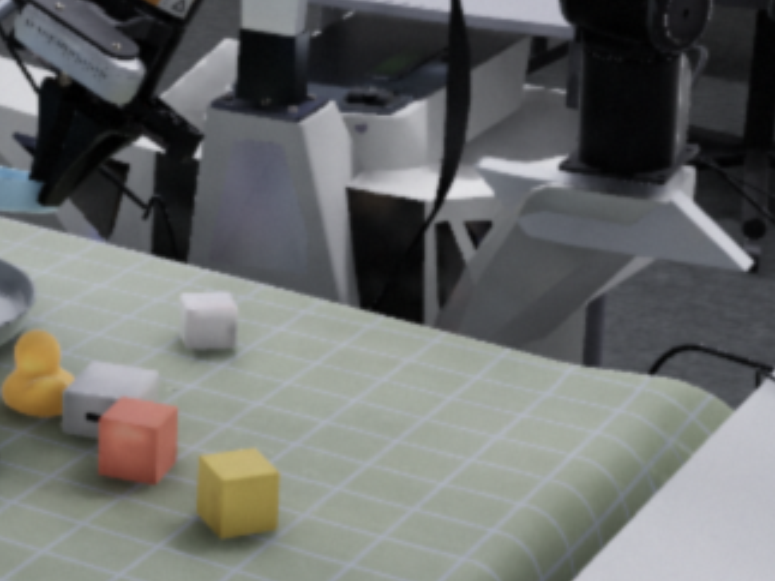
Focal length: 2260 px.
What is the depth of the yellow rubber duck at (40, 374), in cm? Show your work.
Actual span: about 5.0 cm
Edge pixels: (28, 415), (52, 336)
Apparent span = sqrt((52 - 28)^2 + (415 - 336)^2) = 83 px
Distance = focal length * actual span / apparent span = 2260 * 5.0 / 83 = 136.1 cm
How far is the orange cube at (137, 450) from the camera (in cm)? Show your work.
Actual span: about 4.8 cm
Edge pixels: (137, 399), (137, 481)
Apparent span = 481 - 399 = 82 px
Distance = focal length * actual span / apparent span = 2260 * 4.8 / 82 = 132.3 cm
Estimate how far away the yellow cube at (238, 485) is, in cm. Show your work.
Actual span: about 4.8 cm
Edge pixels: (238, 448), (238, 534)
Apparent span = 534 - 448 = 86 px
Distance = focal length * actual span / apparent span = 2260 * 4.8 / 86 = 126.1 cm
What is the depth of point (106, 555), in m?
1.194
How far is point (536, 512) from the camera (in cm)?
125.7
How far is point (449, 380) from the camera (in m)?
1.434
